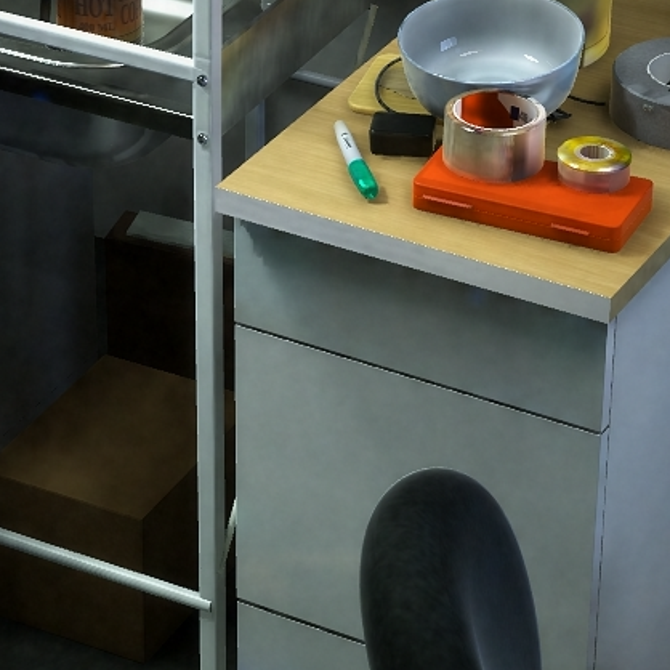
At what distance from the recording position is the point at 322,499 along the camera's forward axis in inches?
123.63

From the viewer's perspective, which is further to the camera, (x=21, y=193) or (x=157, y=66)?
(x=21, y=193)

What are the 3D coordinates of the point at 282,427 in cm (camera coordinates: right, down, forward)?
(-4.9, 8.7, 312.3)

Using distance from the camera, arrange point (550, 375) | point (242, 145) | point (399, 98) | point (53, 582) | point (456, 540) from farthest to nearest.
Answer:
point (242, 145) → point (53, 582) → point (399, 98) → point (550, 375) → point (456, 540)

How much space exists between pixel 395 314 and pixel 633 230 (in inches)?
9.20

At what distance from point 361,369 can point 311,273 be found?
0.336 feet

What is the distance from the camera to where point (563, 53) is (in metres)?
3.112

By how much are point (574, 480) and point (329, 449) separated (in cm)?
25.8

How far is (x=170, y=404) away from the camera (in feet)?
13.075

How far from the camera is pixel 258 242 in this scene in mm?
3032

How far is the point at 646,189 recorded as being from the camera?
2.938 m

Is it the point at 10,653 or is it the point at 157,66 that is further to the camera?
the point at 10,653

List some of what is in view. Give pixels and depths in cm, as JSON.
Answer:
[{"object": "bowl", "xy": [481, 36], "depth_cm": 315.2}, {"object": "black adapter", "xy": [401, 130], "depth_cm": 303.3}]

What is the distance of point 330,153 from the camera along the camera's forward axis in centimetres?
305.0

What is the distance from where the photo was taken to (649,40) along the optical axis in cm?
314.6

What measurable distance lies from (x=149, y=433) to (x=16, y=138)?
69.8cm

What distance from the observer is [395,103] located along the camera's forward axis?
10.222 ft

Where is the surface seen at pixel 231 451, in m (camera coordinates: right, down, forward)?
(-0.124, 0.140, 3.962)
